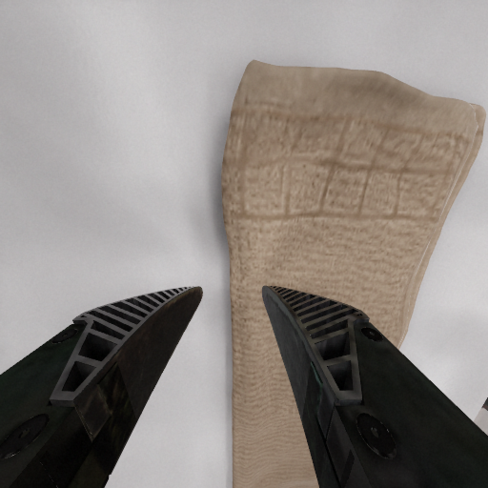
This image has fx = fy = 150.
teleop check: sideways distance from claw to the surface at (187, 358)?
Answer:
Just about 0.045 meters left.
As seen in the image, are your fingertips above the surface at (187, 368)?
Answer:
Yes.
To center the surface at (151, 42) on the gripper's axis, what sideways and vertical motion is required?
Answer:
Go 0.042 meters left and 0.134 meters up.
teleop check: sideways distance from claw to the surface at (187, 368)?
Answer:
Just about 0.046 meters left.
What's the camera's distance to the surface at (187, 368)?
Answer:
About 0.140 meters from the camera.
